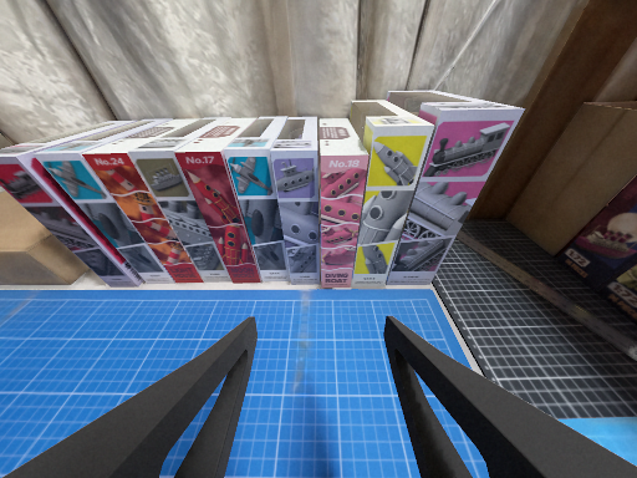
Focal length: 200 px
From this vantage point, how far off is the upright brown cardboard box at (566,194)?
29.5 cm
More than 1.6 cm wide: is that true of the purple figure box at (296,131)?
yes
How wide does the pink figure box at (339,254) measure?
4.0 cm
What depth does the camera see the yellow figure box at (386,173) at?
17.9 cm
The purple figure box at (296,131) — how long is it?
21.7 cm
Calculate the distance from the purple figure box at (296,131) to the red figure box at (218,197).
10.9 cm
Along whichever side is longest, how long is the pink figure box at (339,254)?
21.8 cm
